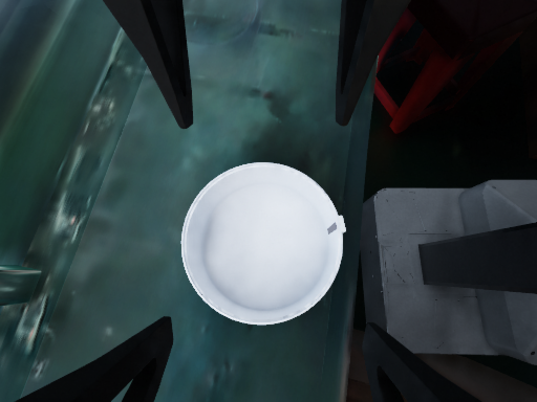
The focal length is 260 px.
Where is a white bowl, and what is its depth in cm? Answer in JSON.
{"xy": [275, 246], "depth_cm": 34.2}
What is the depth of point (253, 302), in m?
0.322
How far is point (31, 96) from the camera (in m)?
0.425
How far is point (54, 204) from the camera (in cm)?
36.7
